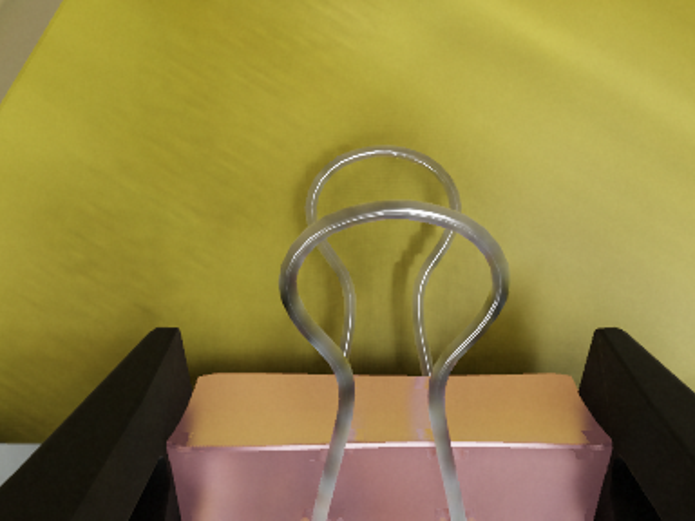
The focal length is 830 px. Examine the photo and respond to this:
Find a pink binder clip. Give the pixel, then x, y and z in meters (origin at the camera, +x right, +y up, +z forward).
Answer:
(359, 424), at (0.001, -0.019, 0.097)

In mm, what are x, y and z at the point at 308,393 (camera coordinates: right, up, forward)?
(-5, -17, 105)

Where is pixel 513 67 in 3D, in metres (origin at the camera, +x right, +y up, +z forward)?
(0.024, 0.028, 0.122)

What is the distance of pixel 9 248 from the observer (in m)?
0.122

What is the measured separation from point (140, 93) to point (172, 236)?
2.2 centimetres

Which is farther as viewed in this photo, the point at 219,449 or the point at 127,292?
the point at 127,292

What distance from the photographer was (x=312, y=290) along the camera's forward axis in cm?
12.2

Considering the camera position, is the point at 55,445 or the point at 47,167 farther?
the point at 47,167

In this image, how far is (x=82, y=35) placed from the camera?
0.122 meters

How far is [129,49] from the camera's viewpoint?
4.82 inches

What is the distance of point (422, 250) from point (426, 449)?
0.038 metres

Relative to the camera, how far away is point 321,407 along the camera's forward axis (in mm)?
101

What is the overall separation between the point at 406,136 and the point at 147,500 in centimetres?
6.2

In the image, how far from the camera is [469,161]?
12.2cm

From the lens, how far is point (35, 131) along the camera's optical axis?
0.122 metres

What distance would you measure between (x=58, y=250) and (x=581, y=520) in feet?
0.264

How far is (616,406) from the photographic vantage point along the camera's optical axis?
89mm
